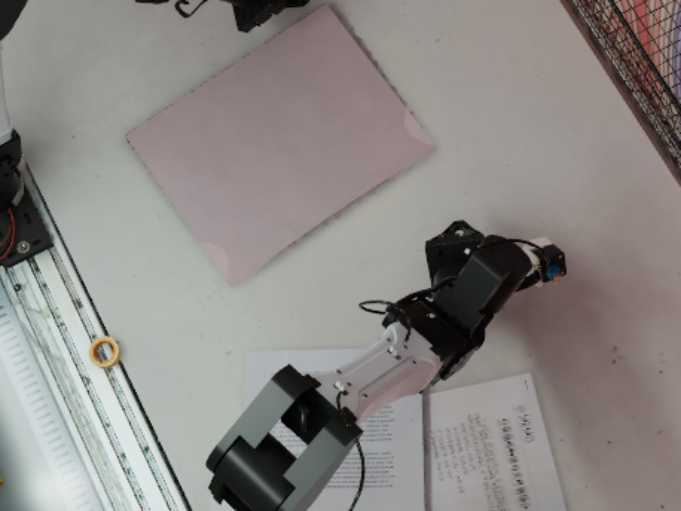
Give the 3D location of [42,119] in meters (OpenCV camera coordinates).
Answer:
(-0.385, -0.176, 1.678)

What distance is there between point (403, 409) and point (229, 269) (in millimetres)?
276

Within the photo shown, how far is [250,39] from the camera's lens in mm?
1702

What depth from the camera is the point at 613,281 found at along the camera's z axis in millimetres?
1566

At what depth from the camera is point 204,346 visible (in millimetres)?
1562

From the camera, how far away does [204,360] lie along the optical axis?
155.6 cm

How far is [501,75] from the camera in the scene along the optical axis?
1666 mm

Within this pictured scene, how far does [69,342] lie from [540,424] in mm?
578

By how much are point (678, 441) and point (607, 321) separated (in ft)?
0.529

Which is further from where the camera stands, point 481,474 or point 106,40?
point 106,40

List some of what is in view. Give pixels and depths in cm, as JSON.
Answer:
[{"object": "white printed paper", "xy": [504, 504], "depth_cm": 147.8}, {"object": "pink folder", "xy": [320, 127], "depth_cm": 164.3}]

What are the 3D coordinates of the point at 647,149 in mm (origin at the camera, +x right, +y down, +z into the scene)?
(369, -126, 1622)

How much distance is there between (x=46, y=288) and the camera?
1.612m

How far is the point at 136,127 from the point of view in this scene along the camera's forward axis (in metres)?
1.668

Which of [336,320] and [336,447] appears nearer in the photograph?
[336,447]

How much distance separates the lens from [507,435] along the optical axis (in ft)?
4.938

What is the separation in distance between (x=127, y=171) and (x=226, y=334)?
255 mm

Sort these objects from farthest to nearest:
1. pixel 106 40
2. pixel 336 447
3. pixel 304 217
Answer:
1. pixel 106 40
2. pixel 304 217
3. pixel 336 447
